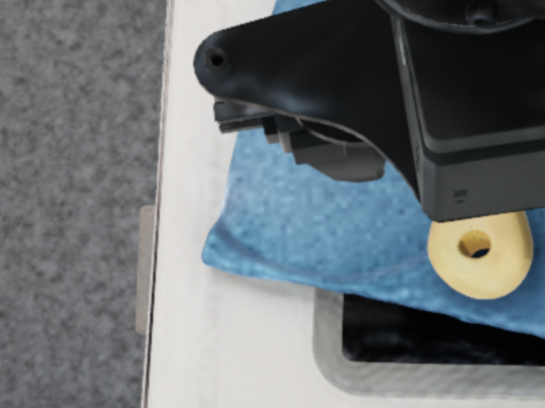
**Question:** Can you tell how far the point at 66,399 is from the camera?
**Answer:** Its depth is about 43.8 inches.

**Question:** What is the depth value of the point at 436,67?
**Answer:** Approximately 10.7 inches.

**Question:** Not the pixel distance, the real one: how far is the point at 485,226 from the point at 436,67?
**Answer:** Looks like 6.3 inches.

**Question:** The point at 94,405 — depth?
**Answer:** Looks like 43.7 inches.

**Question:** Seen from the camera, which is farther off, the point at 485,226 or the point at 227,116?
**Answer:** The farther one is the point at 485,226.

